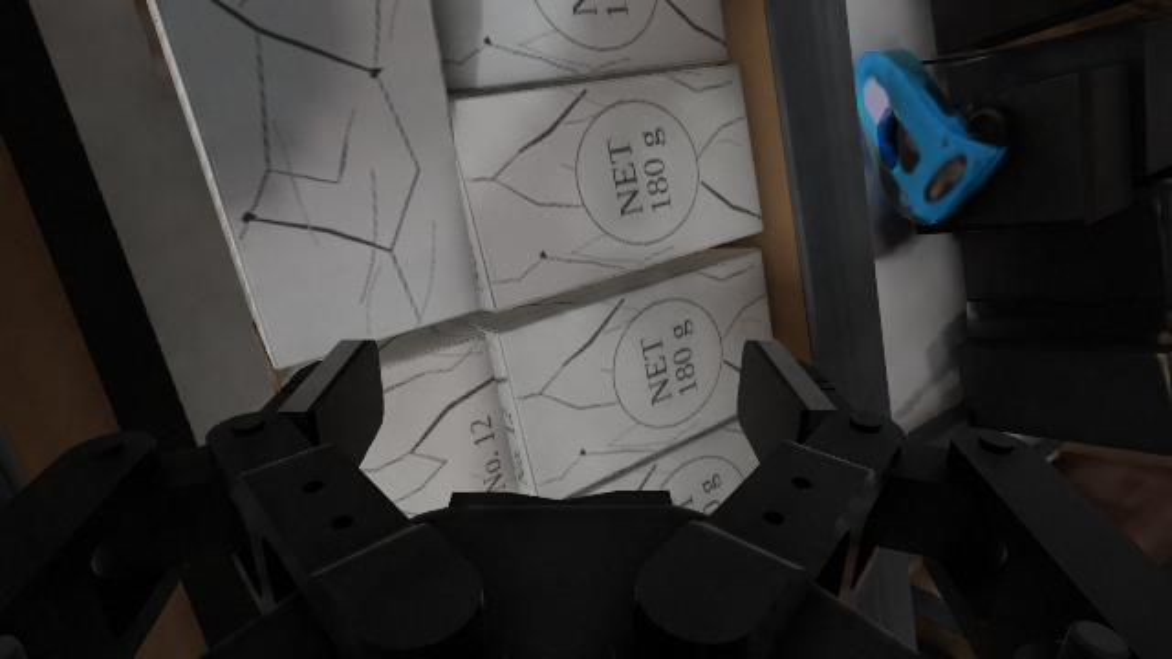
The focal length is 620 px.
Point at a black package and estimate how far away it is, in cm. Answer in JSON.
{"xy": [1077, 149], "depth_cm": 77.5}
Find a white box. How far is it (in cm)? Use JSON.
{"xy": [676, 158], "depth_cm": 26.7}
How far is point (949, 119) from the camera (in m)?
0.859
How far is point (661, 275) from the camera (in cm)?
28.3
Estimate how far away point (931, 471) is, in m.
0.100
